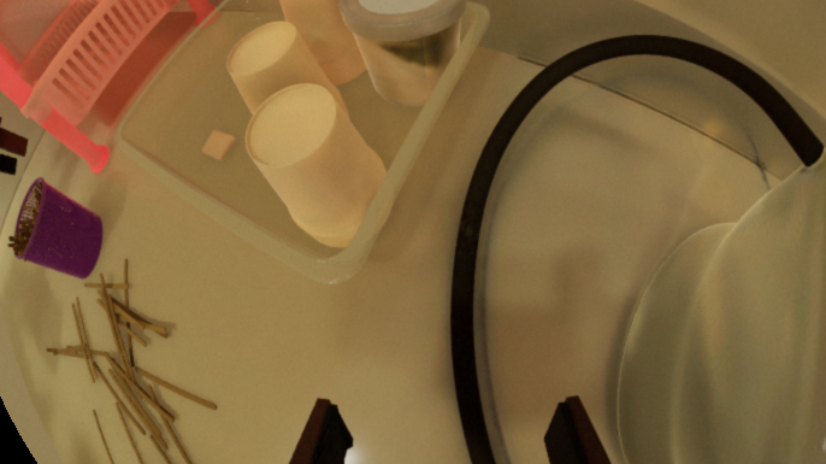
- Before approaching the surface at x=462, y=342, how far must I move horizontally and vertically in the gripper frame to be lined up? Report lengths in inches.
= right: 0.4, then down: 1.4
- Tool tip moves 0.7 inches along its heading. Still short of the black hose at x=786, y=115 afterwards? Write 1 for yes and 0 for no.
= 1
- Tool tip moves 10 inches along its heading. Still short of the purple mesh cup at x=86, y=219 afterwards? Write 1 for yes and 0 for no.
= 0
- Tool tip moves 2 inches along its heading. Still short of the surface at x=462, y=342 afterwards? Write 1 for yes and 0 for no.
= 1
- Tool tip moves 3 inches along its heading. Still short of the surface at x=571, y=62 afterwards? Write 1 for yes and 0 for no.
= 1
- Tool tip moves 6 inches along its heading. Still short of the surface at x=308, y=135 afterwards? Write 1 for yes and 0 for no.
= 0
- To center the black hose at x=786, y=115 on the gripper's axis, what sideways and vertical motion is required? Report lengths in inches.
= right: 6.3, then up: 4.4
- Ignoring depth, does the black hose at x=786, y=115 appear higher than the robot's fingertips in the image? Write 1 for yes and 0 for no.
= 1
